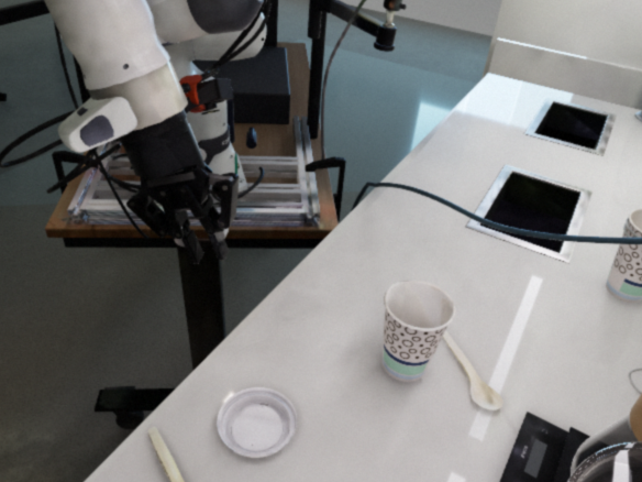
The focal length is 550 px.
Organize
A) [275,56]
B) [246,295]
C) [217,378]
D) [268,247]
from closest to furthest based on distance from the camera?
1. [217,378]
2. [268,247]
3. [275,56]
4. [246,295]

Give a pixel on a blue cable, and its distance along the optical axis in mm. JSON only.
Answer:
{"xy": [584, 239], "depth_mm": 694}

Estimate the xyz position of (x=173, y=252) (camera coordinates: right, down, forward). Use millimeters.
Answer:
(-609, 48, 2262)

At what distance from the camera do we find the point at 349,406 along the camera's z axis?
688 millimetres

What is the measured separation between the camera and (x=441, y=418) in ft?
2.243

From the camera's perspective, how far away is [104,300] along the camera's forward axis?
2010 millimetres

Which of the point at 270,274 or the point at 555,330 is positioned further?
the point at 270,274

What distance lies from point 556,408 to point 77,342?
1.602 meters

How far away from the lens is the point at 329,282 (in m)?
0.874

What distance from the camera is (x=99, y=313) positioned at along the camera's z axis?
1960 millimetres

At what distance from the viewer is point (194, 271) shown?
1.205 m

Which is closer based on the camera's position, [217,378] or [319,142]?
[217,378]

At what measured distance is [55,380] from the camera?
1.717m

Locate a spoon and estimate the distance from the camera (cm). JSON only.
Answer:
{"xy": [489, 401], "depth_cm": 70.7}

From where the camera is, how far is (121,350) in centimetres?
183.1

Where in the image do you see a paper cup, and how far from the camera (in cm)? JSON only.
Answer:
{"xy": [402, 351], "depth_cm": 68.5}

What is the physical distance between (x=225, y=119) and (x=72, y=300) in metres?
1.254

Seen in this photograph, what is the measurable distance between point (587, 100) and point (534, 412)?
3.911 feet

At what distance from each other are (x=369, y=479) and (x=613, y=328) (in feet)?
1.542

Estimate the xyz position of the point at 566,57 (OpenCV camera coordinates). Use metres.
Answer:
(0.706, -0.526, 1.590)

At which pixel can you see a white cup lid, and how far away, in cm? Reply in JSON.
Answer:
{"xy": [264, 435], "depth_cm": 64.4}
